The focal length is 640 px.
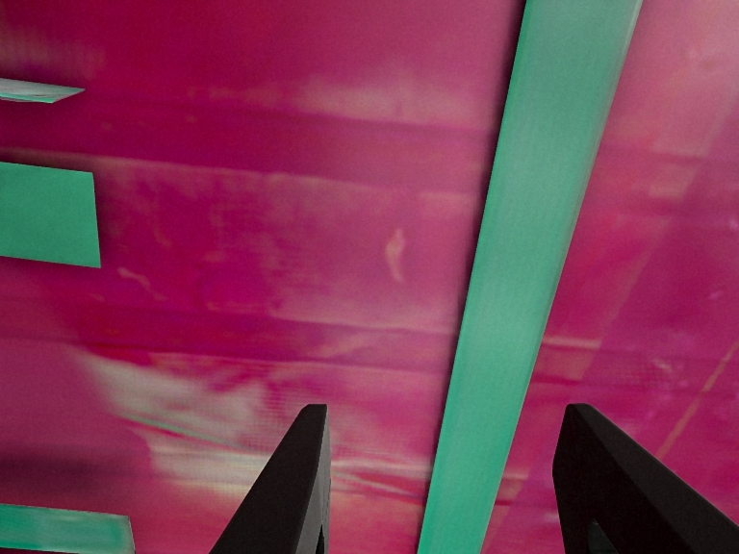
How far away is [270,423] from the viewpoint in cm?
13.5

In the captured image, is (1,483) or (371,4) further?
(1,483)

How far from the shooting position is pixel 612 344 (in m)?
0.122

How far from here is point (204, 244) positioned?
0.360 ft

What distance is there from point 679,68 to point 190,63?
2.79 inches

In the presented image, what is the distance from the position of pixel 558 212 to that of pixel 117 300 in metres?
0.079

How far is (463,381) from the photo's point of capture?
125 millimetres

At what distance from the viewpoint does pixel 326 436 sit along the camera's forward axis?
0.275 feet

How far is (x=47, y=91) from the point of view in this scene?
8.9 centimetres

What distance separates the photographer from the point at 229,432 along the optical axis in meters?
0.136

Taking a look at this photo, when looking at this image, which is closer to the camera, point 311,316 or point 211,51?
point 211,51

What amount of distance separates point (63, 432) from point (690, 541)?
0.124 meters

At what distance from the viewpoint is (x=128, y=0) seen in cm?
8.8

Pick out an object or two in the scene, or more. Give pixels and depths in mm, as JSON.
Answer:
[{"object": "green strip", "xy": [530, 152], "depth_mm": 98}]

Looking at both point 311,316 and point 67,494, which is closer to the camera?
point 311,316

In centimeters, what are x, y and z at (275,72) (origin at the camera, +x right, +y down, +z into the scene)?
(-1.4, -3.0, 9.3)

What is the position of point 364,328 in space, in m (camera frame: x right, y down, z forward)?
(-0.001, 0.010, 0.120)

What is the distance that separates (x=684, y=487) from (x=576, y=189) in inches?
2.01
